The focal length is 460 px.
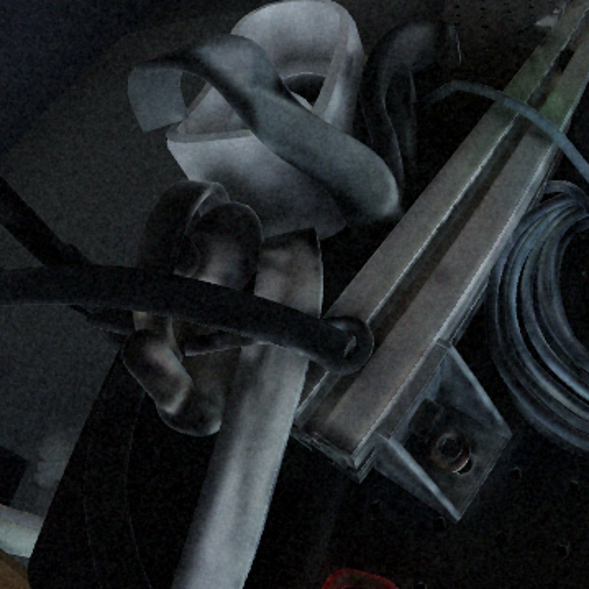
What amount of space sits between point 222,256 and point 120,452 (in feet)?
0.35

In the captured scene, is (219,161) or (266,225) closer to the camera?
(219,161)

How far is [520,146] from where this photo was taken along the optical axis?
197 millimetres

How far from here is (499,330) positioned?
0.576ft

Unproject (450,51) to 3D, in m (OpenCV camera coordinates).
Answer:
(0.104, -0.165, 0.272)

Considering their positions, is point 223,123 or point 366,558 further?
point 223,123

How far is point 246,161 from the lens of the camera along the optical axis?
20.0cm

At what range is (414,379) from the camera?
0.14 m

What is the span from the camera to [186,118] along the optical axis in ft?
0.73

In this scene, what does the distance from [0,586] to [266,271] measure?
0.38 m

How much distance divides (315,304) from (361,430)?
0.05 metres

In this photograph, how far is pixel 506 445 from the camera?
0.498 feet

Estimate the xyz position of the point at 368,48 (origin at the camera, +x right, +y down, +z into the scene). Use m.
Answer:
(0.070, -0.225, 0.382)

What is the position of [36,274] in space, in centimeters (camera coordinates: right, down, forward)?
(-8.4, -1.0, 13.7)

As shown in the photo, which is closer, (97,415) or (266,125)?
(266,125)

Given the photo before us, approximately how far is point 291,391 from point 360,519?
0.06m

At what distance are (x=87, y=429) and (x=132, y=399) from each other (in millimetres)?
31

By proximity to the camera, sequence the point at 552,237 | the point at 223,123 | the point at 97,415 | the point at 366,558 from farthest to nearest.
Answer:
the point at 223,123
the point at 97,415
the point at 552,237
the point at 366,558

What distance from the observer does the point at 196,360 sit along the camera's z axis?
18.1 cm

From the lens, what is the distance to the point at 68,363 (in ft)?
4.36

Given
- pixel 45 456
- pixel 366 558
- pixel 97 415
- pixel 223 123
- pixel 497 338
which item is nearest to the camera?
pixel 366 558

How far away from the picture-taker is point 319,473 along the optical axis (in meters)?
0.18
